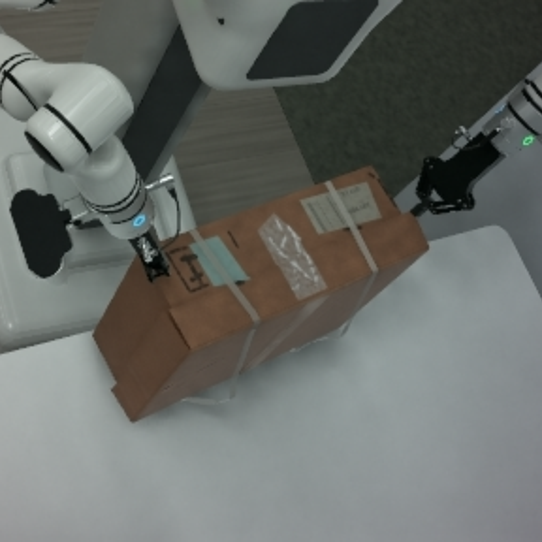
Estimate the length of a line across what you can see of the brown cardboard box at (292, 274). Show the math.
Physical size ≈ 47.3 cm
Endpoints: (107, 363), (414, 216)
Size in the image = √((414 - 107)² + (363 - 216)²) = 340 px
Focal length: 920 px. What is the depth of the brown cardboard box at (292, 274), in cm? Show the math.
Distance from the camera = focal length × physical size / size in the image = 920 × 47.3 / 340 = 128.0 cm
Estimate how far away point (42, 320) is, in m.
1.835
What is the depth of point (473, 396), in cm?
154.1
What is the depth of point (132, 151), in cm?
163.1
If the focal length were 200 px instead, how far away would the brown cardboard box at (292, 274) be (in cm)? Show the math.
Distance from the camera = focal length × physical size / size in the image = 200 × 47.3 / 340 = 27.8 cm
